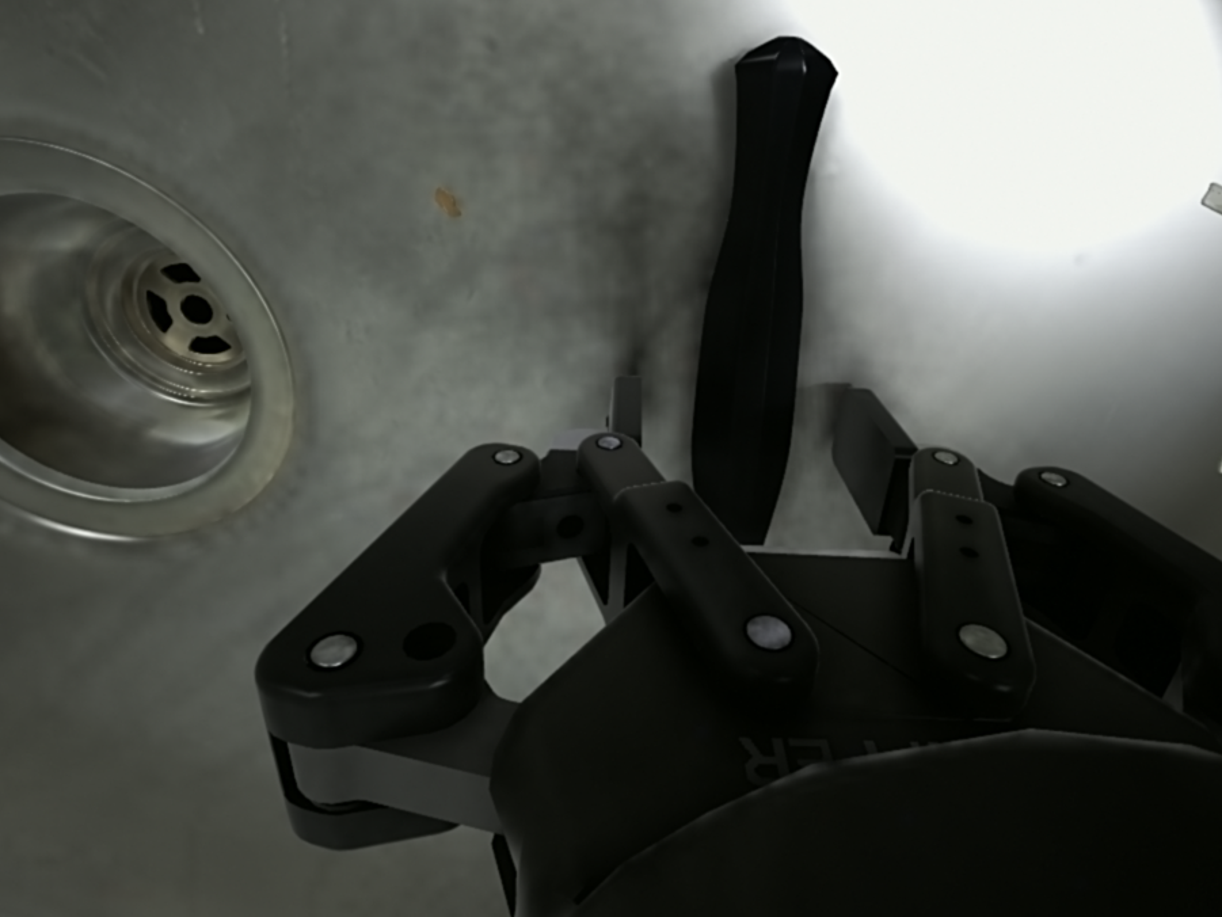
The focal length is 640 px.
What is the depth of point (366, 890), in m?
0.253
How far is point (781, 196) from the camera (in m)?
0.144
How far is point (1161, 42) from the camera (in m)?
0.139
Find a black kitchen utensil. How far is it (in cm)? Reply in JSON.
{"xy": [739, 347], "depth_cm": 15.5}
